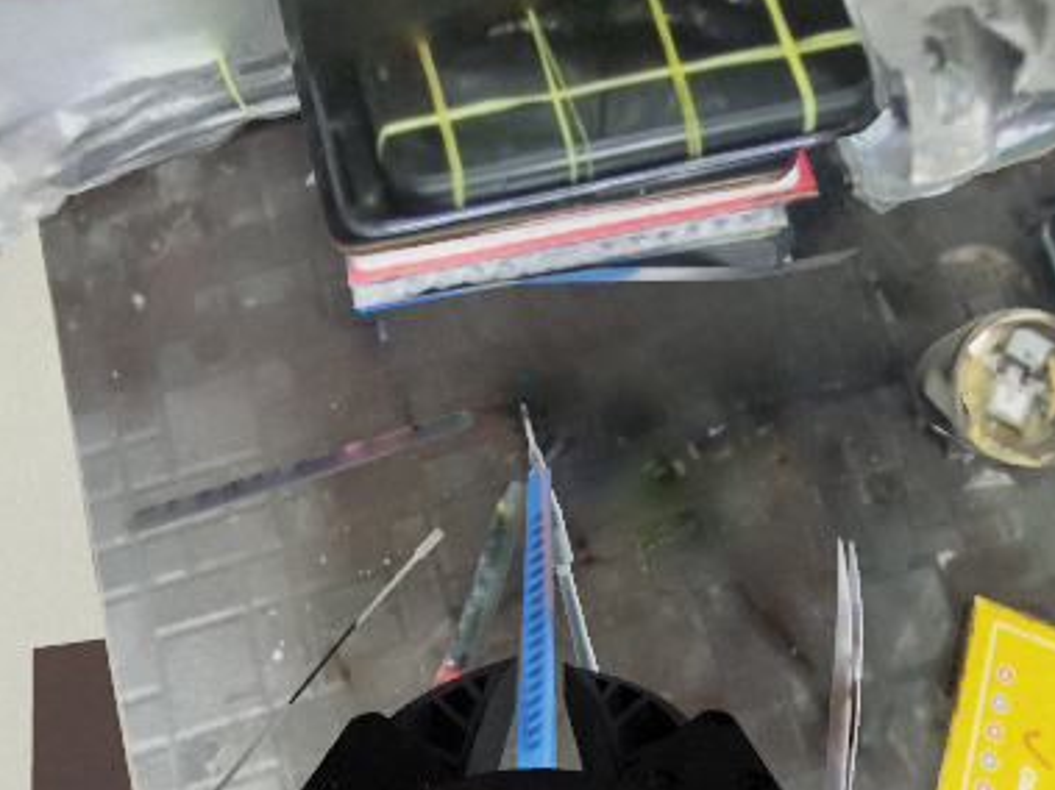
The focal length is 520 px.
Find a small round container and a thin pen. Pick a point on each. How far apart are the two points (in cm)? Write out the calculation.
Small round container: pixel (1039, 360), depth ~ 19.6 cm
Thin pen: pixel (254, 482), depth ~ 20.0 cm
Offset in the image plane ~ 30.3 cm
Depth offset = 20.0 - 19.6 = 0.4 cm
Total distance = sqrt(offset in the image plane**2 + depth offset**2) = sqrt(30.3**2 + 0.4**2) = 30.3 cm
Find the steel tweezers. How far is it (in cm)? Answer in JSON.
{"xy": [847, 705], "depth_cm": 18.8}
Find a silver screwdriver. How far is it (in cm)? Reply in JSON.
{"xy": [577, 627], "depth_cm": 19.3}
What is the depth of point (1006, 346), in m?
0.196
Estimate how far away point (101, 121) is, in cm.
19.5
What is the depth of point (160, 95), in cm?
19.6
